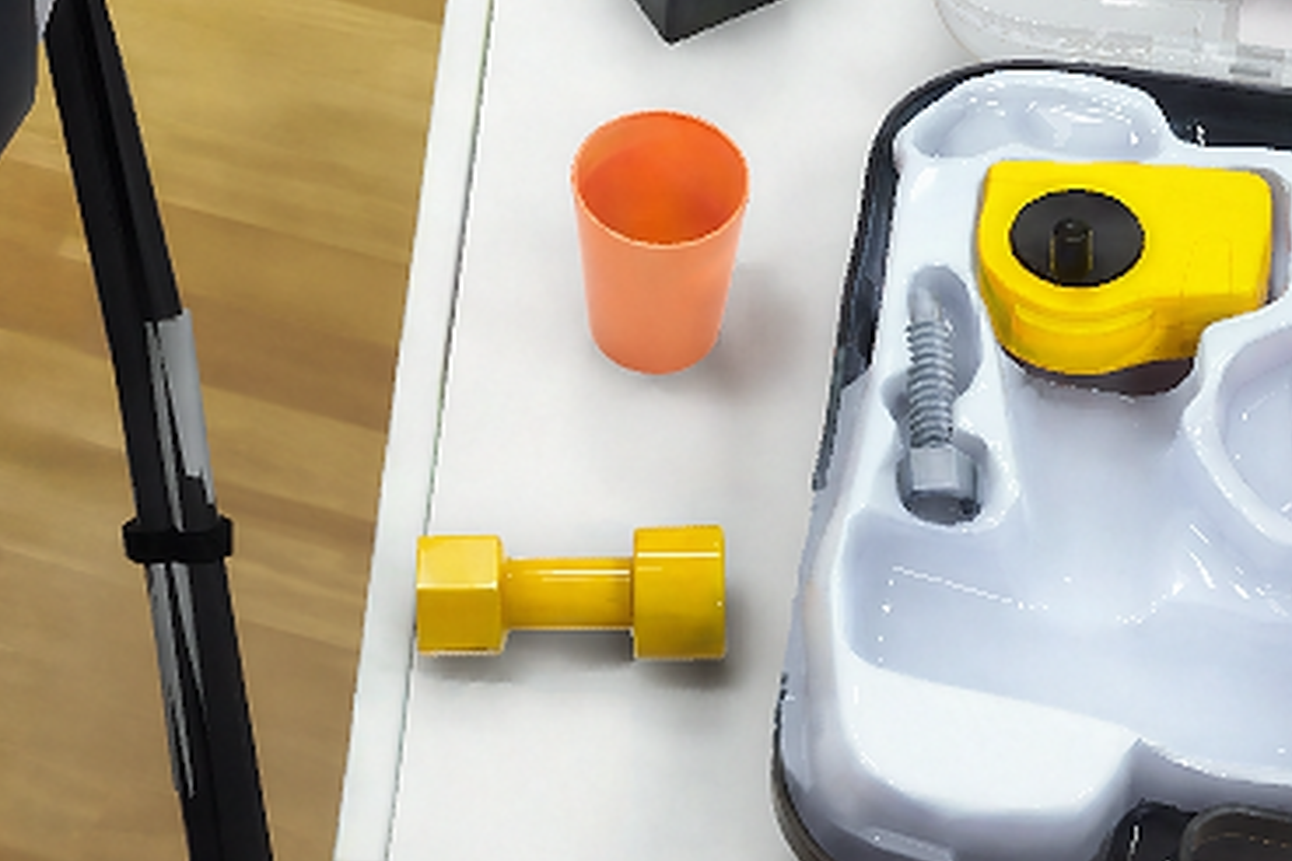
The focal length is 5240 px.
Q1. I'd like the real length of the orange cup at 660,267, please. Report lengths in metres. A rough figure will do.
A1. 0.06 m

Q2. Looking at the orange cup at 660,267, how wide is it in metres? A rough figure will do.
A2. 0.04 m

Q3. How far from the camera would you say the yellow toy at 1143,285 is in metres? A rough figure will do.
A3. 1.15 m

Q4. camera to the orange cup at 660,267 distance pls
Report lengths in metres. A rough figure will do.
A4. 1.16 m

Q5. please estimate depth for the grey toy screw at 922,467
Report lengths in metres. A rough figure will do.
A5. 1.12 m

